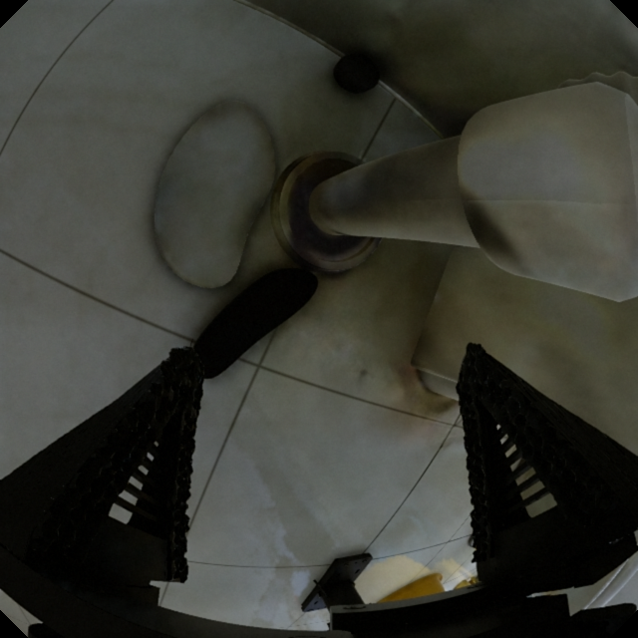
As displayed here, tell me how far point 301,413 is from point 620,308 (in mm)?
287

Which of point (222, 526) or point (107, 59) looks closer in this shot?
point (107, 59)

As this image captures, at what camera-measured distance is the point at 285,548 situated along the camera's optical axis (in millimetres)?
321

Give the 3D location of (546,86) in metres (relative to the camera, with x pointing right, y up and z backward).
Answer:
(0.171, 0.175, -0.126)

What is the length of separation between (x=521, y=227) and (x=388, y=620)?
0.349 ft

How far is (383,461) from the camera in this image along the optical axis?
339 millimetres

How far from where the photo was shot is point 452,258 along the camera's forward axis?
0.30m

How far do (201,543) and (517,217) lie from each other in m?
0.41

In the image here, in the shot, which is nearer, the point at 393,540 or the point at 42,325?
the point at 42,325

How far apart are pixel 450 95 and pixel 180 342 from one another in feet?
1.05

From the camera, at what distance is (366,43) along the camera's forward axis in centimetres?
17.8

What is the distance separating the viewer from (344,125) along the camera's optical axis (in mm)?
225

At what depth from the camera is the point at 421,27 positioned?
0.453ft

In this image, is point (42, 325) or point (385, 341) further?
point (385, 341)

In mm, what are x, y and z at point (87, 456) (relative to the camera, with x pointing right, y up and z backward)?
(-45, -27, -41)

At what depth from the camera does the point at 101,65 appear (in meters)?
0.13

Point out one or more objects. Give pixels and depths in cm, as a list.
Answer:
- flat oval slab [228,180]: 19.5 cm
- black disc [365,77]: 19.6 cm
- white floor pipe [511,171]: 5.7 cm

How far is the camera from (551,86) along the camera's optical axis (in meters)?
0.12
